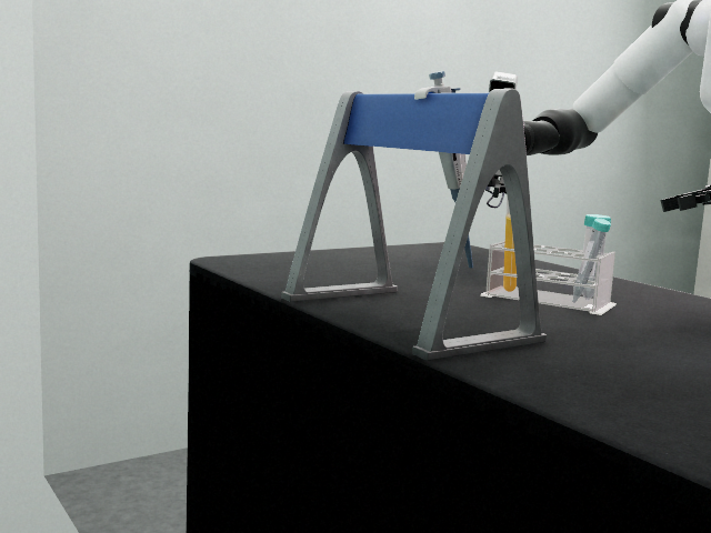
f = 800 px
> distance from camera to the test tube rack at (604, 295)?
1.07 m
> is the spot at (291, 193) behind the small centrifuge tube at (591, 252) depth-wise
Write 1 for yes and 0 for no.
1
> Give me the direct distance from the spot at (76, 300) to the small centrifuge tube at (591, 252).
1.63 m
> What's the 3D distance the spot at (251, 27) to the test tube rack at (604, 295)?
1.65 m
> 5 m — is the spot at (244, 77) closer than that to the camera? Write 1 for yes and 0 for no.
1
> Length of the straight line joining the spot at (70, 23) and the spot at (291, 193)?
0.82 m
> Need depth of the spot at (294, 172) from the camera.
2.56 m
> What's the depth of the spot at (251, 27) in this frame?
2.39 m
